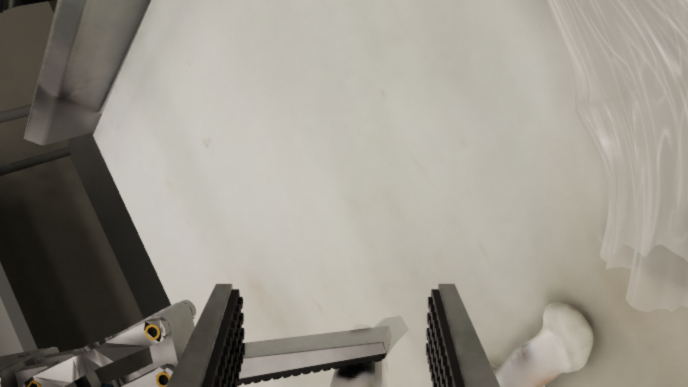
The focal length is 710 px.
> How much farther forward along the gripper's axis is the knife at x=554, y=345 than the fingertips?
21.9 cm
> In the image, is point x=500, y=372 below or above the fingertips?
below
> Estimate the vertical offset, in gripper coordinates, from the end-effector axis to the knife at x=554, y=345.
down by 15.0 cm
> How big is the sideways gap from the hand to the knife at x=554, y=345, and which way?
right by 13.7 cm
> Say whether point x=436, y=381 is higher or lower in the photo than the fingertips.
lower
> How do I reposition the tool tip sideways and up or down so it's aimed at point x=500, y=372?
right by 11.4 cm / down by 19.8 cm
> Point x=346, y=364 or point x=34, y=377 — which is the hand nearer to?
point x=346, y=364
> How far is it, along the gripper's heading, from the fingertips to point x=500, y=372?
26.0 cm
